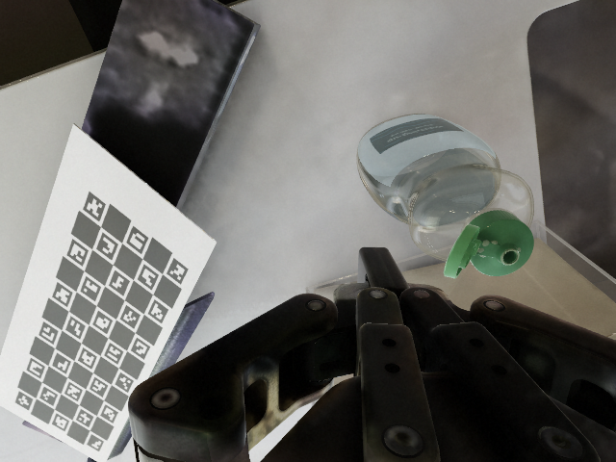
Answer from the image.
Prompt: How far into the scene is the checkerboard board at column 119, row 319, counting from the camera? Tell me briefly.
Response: 37.4 cm.

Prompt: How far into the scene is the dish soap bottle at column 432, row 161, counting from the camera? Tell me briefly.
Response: 26.7 cm.

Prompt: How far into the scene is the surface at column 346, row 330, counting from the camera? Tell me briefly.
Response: 11.9 cm.

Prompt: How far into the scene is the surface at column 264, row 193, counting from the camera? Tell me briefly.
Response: 41.8 cm.

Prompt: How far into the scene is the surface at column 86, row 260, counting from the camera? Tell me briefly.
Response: 35.1 cm.

